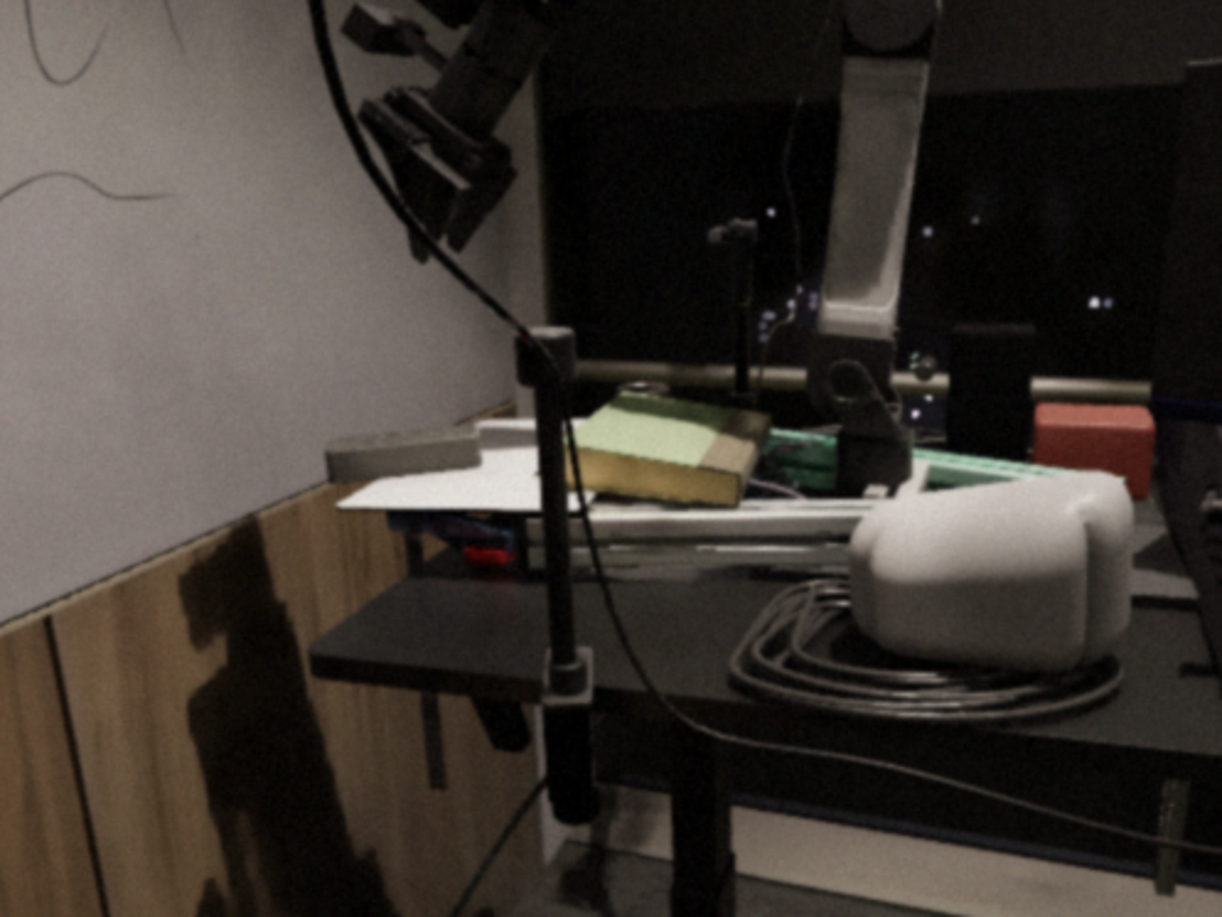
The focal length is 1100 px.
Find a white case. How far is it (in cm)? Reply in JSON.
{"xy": [925, 581], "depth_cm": 62.1}
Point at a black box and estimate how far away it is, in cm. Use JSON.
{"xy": [982, 428], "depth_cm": 95.3}
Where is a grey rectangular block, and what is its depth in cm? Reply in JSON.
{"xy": [465, 443], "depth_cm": 91.8}
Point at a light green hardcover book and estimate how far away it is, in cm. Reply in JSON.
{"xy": [633, 460], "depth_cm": 81.8}
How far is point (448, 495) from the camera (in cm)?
85.3
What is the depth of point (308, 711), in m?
1.335
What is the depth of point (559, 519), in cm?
60.5
